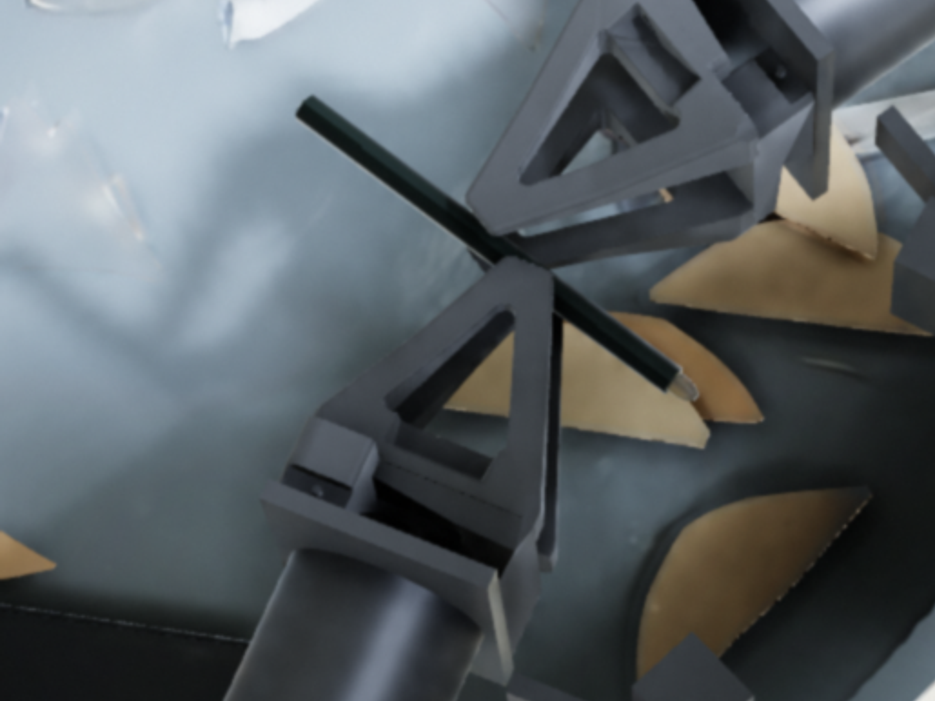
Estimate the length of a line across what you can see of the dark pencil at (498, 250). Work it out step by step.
Real span ≈ 14.2 cm
Opposite edges: (299, 103), (695, 397)
Apparent span = √((695 - 299)² + (397 - 103)²) = 493 px
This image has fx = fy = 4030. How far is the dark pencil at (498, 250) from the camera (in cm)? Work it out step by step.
Depth = focal length · real span / apparent span = 4030 · 14.2 / 493 = 116.1 cm
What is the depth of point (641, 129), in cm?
117.4
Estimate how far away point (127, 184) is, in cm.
130.8
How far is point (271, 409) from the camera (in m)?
1.281
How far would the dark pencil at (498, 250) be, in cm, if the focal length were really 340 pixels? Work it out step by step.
Depth = focal length · real span / apparent span = 340 · 14.2 / 493 = 9.8 cm
